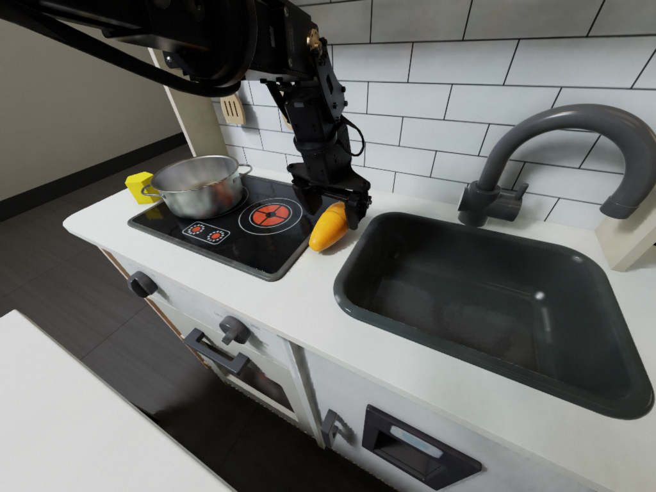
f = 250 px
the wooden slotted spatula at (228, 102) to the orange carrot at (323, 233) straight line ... 29 cm
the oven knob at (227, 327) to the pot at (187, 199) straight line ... 17 cm
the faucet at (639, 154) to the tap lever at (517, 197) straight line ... 10 cm
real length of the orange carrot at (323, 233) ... 5 cm
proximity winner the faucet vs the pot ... the faucet
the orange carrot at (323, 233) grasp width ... 3 cm
